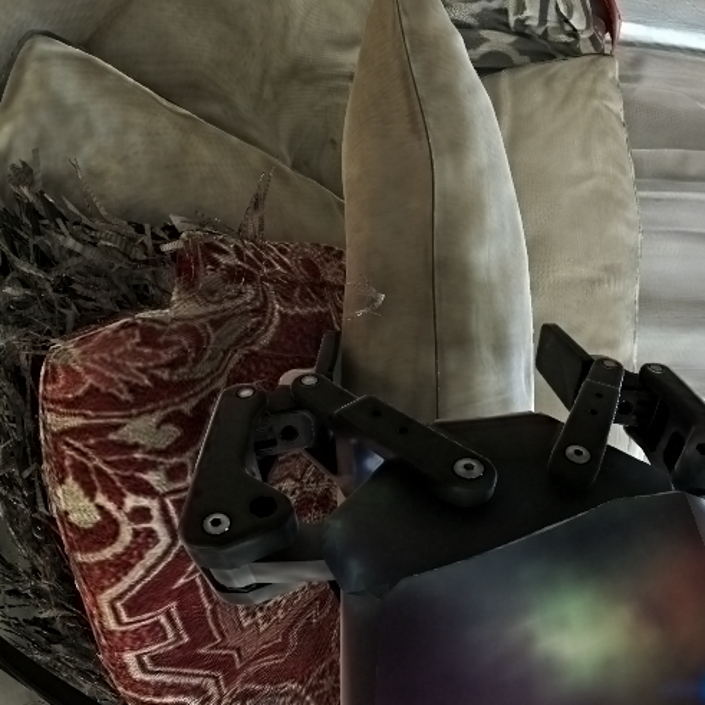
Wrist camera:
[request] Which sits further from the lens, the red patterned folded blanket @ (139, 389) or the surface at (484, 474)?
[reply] The red patterned folded blanket @ (139, 389).
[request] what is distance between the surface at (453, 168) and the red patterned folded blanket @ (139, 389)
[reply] Around 131 millimeters.
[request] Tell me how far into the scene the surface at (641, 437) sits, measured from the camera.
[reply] Around 106 millimeters.
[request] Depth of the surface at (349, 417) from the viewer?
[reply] Around 92 millimeters.
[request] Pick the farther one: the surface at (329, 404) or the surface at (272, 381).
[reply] The surface at (272, 381).
